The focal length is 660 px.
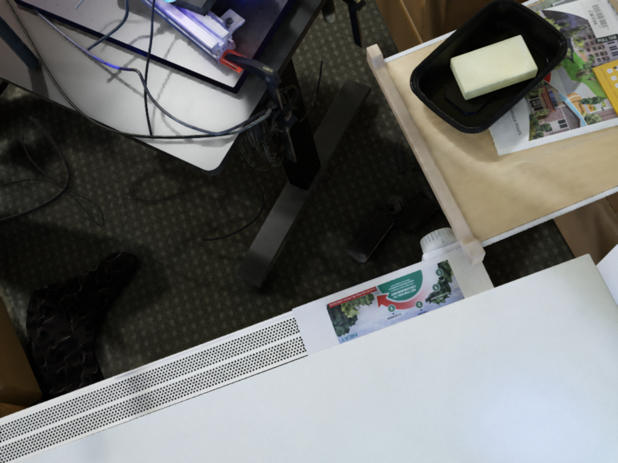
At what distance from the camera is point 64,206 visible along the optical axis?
186.2 cm

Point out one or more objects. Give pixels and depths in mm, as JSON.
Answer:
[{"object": "black container", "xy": [431, 72], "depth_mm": 1030}, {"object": "crumpled dark cloth", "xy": [79, 303], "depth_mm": 1739}, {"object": "pale yellow sponge", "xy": [498, 64], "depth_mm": 1008}]

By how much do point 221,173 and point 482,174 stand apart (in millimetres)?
986

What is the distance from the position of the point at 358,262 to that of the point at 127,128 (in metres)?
0.801

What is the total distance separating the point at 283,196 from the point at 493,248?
544mm

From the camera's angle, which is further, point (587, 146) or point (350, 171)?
point (350, 171)

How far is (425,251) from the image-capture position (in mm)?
1076

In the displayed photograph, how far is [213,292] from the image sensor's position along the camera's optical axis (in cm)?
171.8

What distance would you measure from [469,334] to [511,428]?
11.9cm

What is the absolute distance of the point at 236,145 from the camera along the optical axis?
101.5cm

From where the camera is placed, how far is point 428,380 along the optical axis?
81.4cm

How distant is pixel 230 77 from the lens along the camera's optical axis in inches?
40.28

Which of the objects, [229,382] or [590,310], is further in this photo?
[229,382]

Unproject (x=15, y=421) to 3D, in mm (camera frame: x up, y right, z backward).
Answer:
(-297, -458, -1037)

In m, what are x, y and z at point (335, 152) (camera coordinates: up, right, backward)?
(0.206, 0.069, -1.736)

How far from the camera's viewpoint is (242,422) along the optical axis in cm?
82.5

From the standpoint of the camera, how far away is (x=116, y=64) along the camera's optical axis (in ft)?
3.553

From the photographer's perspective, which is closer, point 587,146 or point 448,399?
point 448,399
